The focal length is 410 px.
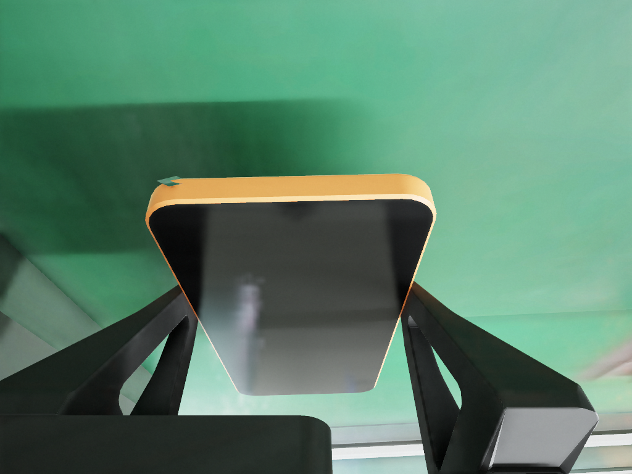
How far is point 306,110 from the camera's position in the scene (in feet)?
0.433

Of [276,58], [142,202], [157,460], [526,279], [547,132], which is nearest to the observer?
[157,460]

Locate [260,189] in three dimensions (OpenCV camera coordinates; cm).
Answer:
(-1.4, -1.2, 10.4)

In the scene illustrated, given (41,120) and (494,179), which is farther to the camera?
(494,179)

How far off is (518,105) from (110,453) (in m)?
0.145

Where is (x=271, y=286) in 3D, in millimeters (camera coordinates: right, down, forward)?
(-15, 17, 137)

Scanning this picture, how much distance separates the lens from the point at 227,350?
0.181 m

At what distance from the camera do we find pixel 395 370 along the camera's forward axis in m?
0.343

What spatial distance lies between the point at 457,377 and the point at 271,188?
6.6 centimetres

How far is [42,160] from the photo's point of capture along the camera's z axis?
0.473ft

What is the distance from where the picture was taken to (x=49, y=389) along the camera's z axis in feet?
0.272

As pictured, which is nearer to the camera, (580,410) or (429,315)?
(580,410)

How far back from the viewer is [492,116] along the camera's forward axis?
0.450ft

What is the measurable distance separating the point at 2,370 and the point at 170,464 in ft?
0.434

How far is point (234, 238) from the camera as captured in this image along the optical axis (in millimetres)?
115

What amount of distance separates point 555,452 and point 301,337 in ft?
0.333

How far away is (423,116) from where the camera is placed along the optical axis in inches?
5.35
